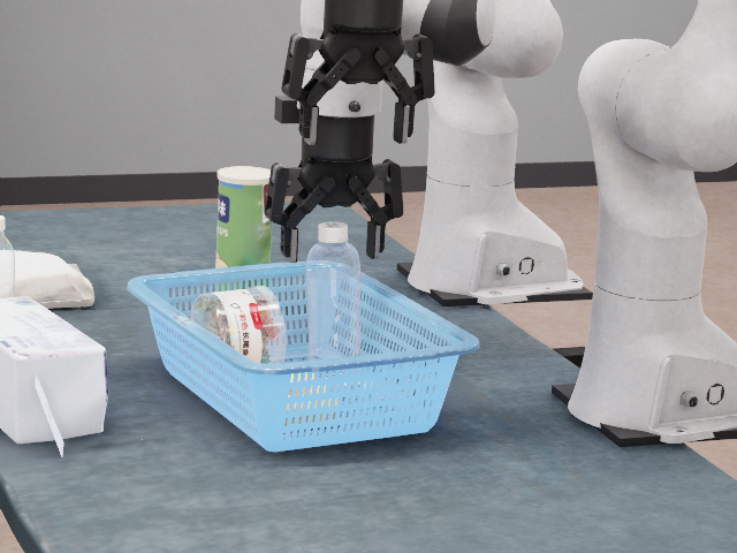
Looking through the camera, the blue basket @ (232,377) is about 2.0 meters away.
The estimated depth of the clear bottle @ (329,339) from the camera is 2.2 meters.
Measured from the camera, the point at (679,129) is 2.0 meters away.
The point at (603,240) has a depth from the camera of 2.1 meters.
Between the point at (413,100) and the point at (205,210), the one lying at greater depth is the point at (205,210).
